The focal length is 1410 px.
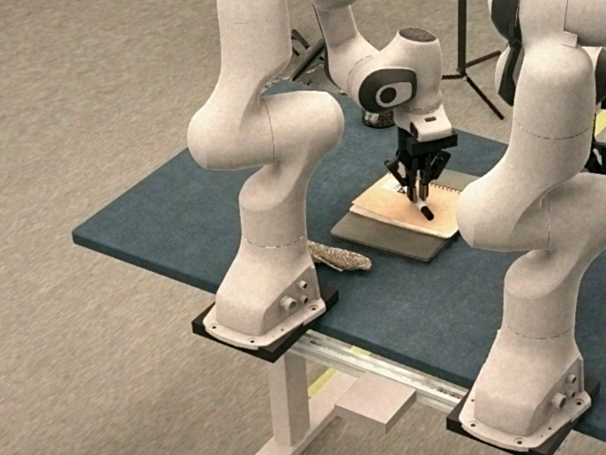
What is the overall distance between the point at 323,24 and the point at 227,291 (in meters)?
0.509

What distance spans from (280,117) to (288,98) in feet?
0.132

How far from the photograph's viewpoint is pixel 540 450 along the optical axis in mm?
2115

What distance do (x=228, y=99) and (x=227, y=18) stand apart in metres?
0.127

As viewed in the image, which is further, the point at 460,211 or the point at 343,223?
the point at 343,223

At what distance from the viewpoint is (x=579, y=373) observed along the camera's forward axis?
2.187 metres

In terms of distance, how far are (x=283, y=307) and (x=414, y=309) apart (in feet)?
0.801

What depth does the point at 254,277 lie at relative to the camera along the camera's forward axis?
7.805ft

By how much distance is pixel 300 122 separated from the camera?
226.4 centimetres

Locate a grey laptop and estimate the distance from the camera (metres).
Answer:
(403, 248), 2.603 metres

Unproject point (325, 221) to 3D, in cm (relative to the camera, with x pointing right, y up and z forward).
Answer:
(4.2, 1.2, 272.4)

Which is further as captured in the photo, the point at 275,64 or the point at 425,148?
the point at 425,148

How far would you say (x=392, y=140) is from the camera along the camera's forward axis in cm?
297.0

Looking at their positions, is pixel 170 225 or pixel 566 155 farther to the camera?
pixel 170 225

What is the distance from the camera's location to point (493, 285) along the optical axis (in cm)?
251.7

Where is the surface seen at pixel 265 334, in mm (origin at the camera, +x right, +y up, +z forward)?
(-63, -180, 2385)

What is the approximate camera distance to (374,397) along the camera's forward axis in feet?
7.665

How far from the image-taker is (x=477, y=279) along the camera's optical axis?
8.320 feet
